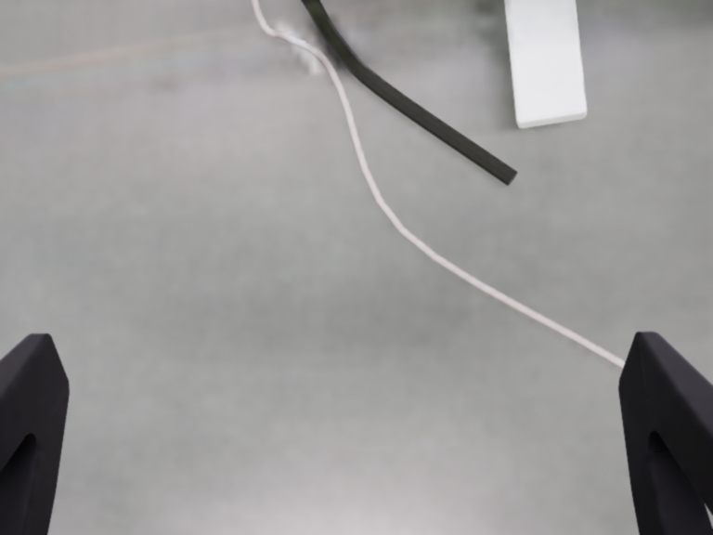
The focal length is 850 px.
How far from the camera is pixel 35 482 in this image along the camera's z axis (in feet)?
0.407

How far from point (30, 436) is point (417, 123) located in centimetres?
73.7

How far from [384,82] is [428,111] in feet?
0.174

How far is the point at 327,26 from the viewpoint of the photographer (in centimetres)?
85.1

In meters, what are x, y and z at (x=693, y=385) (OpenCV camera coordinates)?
(0.045, 0.016, 0.114)

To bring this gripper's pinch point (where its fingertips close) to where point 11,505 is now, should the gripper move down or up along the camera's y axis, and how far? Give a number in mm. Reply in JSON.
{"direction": "down", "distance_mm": 20}

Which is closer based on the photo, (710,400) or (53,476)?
(710,400)

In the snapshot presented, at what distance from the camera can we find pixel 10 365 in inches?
4.70

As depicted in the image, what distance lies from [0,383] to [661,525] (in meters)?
0.094

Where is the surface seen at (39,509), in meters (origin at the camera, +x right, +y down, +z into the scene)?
(-0.047, 0.036, 0.126)

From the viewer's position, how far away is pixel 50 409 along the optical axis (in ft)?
0.426

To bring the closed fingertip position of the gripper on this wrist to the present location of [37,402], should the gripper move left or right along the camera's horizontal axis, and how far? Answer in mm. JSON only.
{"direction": "left", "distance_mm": 45}

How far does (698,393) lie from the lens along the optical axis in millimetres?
112

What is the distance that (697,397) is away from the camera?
0.111 metres

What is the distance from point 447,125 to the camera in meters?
0.825

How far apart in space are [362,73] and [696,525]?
757 mm

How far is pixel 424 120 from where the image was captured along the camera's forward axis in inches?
32.50

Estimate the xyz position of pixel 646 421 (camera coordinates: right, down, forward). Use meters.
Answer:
(0.043, 0.023, 0.126)

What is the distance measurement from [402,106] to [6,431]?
0.746 metres

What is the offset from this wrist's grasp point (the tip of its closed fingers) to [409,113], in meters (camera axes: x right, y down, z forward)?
(0.054, -0.164, 0.696)

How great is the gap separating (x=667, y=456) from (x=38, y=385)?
9.3 centimetres

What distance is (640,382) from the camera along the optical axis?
0.421 ft

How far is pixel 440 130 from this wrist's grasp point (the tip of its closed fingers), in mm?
707
